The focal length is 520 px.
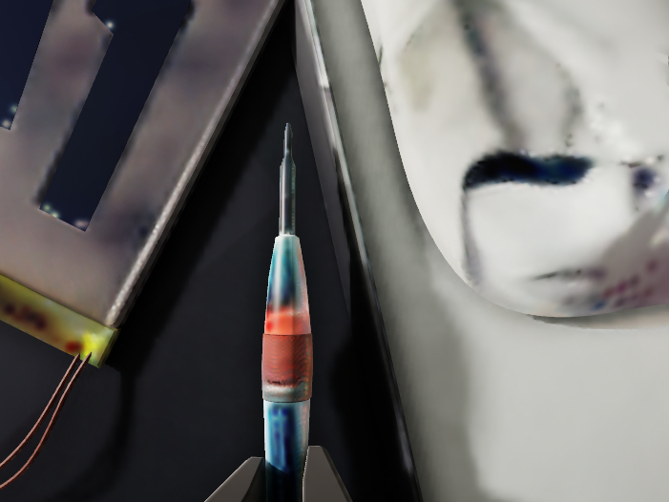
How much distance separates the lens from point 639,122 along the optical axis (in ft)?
0.326

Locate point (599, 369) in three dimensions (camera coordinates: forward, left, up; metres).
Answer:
(0.114, -0.058, -0.026)

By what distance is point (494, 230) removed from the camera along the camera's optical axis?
0.102 meters

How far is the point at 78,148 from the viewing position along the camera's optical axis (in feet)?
0.351

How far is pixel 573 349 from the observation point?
0.114 meters

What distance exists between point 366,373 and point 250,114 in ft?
0.204

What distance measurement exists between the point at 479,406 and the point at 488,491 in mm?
18

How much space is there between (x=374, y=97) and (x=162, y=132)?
0.047 metres

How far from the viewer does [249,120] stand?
0.377 ft

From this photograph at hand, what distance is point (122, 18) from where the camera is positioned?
0.356ft

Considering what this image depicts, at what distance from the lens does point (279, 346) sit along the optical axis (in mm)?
96

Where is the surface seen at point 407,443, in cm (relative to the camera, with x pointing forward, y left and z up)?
(10.5, -1.5, -3.9)

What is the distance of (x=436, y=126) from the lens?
10.5cm

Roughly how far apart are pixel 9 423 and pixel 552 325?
11.9 centimetres
